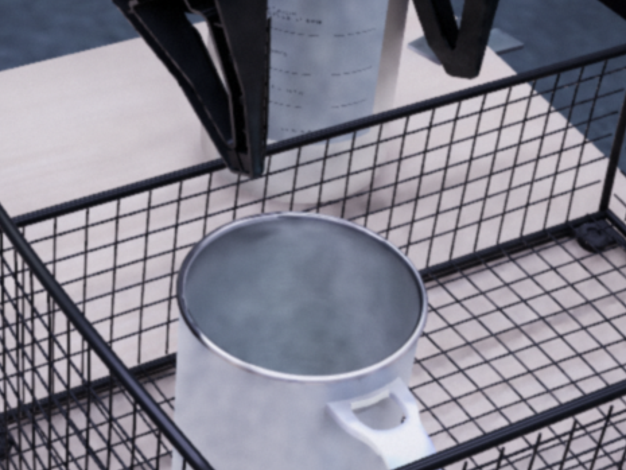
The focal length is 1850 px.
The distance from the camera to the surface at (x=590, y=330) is 796 millimetres.
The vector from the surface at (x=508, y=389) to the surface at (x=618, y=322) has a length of 70 millimetres.
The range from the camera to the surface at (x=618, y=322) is 802 millimetres.
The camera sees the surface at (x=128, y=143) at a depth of 864 millimetres.
